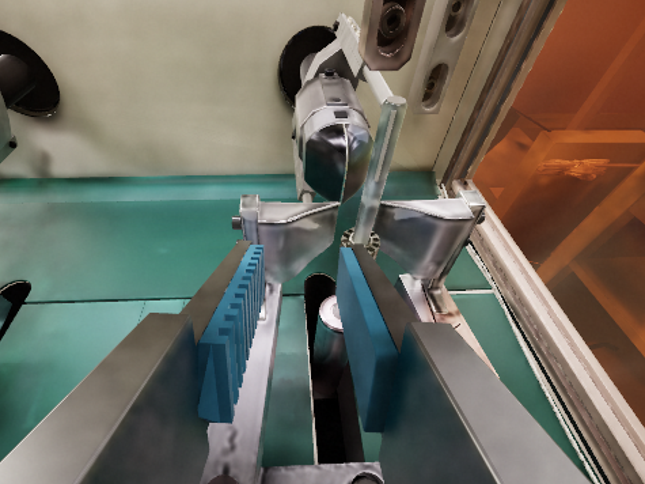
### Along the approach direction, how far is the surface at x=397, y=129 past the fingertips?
0.026m

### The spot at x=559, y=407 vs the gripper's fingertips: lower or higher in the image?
Lower

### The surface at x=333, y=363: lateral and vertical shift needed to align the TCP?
Right by 0.024m and down by 0.107m

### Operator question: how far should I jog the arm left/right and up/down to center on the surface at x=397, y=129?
Right by 0.030m and up by 0.038m

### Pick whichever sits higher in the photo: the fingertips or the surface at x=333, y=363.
The fingertips

